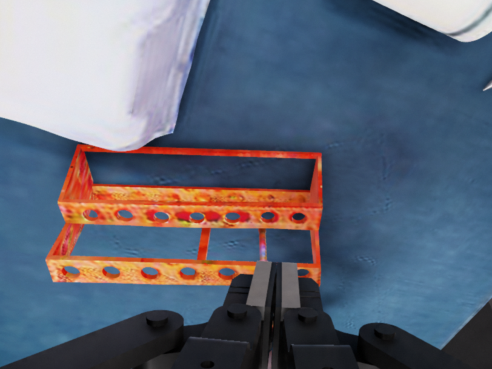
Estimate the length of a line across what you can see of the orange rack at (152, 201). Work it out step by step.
Actual size ≈ 17.8 cm
Edge pixels: (61, 213), (320, 220)
Size in pixels = sqrt((320 - 61)^2 + (220 - 213)^2) = 259 px
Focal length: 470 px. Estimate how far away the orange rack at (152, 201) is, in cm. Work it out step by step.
Distance = focal length * actual size / size in pixels = 470 * 17.8 / 259 = 32.3 cm
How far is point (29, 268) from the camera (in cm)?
42.8
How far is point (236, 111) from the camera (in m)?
0.340
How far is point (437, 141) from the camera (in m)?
0.367
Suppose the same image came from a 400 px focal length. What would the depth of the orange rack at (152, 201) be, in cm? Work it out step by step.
Distance = focal length * actual size / size in pixels = 400 * 17.8 / 259 = 27.5 cm
